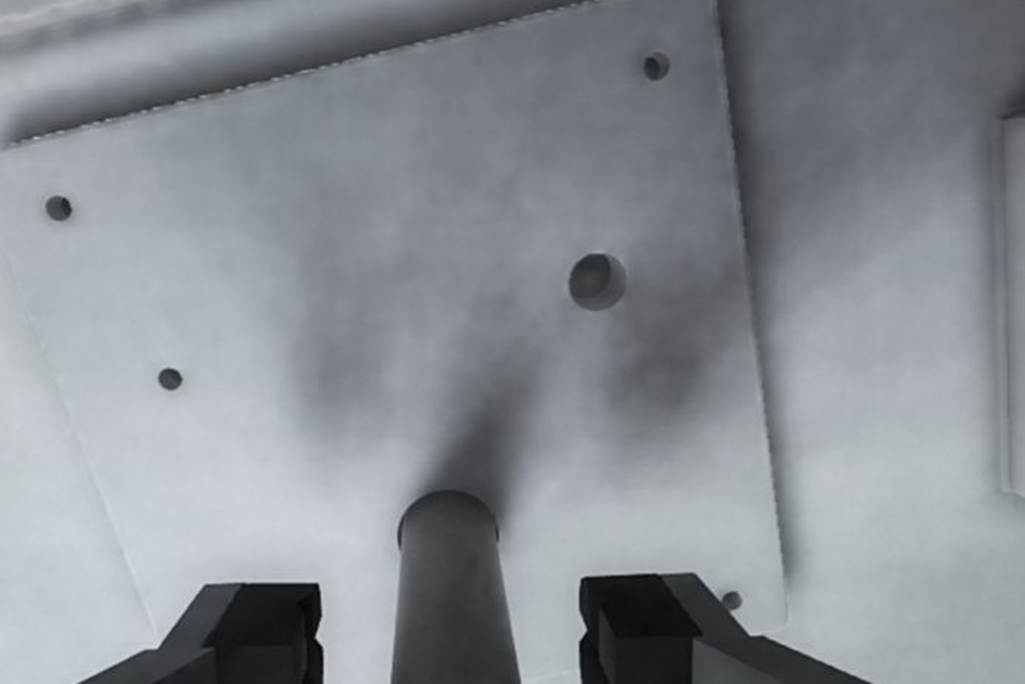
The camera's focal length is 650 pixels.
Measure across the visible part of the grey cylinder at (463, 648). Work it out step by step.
Physical size ≈ 1.5 cm
Edge pixels: (393, 648), (515, 648)
Size in pixels = 515 − 393 = 122 px
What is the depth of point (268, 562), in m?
0.111
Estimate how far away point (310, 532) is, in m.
0.110
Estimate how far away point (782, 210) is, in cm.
10.5
